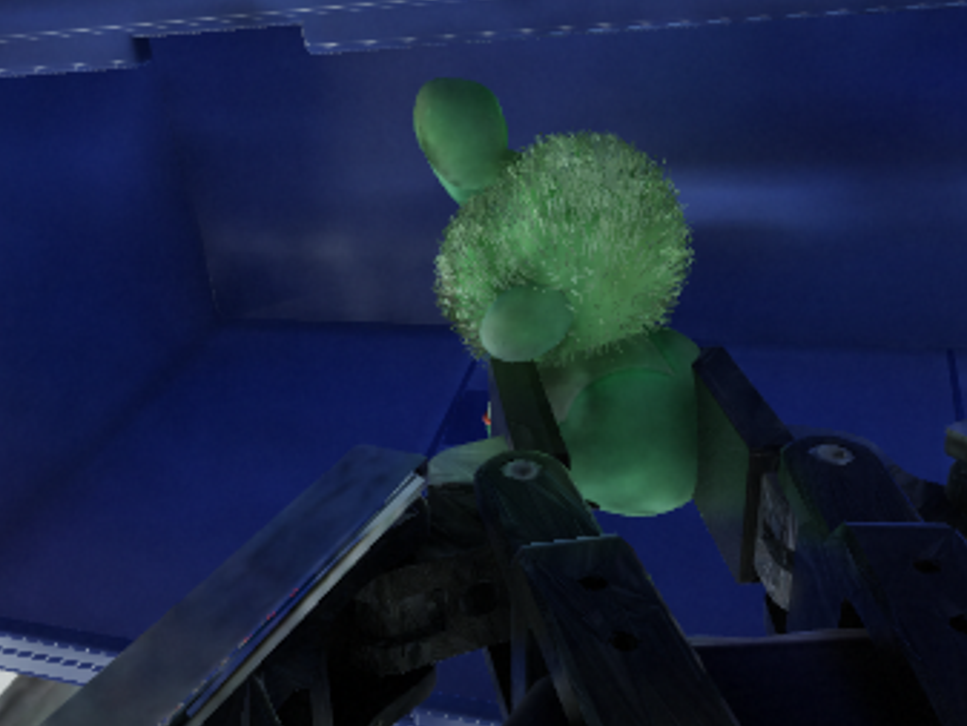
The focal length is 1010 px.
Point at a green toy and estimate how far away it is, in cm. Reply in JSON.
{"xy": [624, 408], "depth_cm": 15.5}
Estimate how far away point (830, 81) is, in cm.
22.8
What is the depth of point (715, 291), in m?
0.260
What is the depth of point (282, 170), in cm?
28.6
